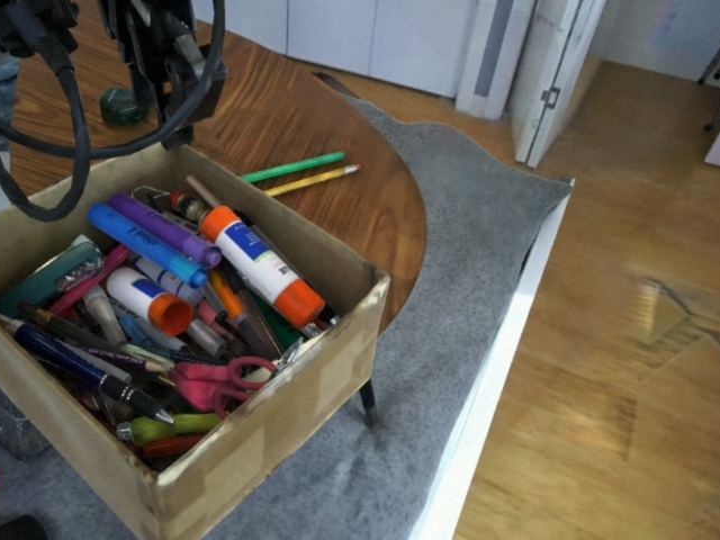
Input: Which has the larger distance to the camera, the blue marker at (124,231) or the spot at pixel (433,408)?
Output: spot at pixel (433,408)
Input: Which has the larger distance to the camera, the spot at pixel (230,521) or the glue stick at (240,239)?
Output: spot at pixel (230,521)
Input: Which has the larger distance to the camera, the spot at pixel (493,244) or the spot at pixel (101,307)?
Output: spot at pixel (493,244)
